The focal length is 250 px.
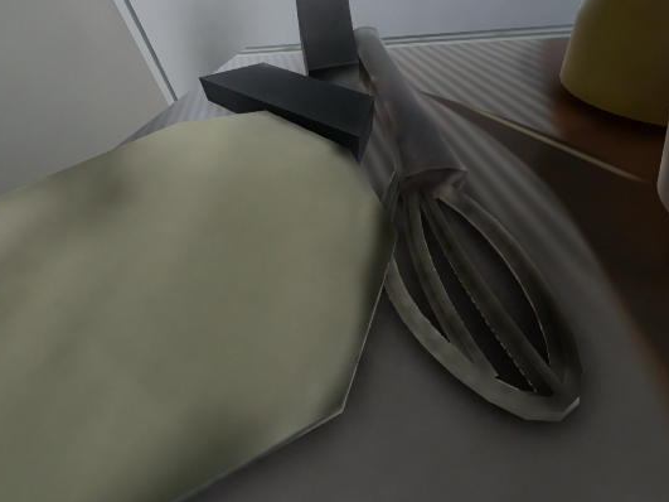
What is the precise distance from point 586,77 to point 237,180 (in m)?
0.170

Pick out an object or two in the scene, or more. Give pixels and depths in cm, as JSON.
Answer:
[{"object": "dark grey block", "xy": [290, 102], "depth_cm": 14.1}]

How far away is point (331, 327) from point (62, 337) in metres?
0.078

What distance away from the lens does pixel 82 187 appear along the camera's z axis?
10.9 cm

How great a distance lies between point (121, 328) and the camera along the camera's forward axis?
0.065 m

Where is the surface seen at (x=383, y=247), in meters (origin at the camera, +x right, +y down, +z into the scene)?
(0.014, -0.001, 0.080)

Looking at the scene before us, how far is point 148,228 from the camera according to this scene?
3.53 inches

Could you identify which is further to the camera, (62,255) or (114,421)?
(62,255)

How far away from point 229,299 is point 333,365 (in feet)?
0.114

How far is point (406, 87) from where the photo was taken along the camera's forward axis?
0.149 meters

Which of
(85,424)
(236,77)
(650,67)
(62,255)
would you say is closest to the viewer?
(85,424)

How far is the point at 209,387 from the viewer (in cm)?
5.5

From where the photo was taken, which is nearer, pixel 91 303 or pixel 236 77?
pixel 91 303

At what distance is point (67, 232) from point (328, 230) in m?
0.105

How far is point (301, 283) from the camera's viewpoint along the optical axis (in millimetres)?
73

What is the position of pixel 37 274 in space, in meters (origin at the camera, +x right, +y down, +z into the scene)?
(-0.106, 0.008, 0.078)

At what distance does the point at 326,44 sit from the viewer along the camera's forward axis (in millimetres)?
178

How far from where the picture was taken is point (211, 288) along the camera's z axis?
72 mm
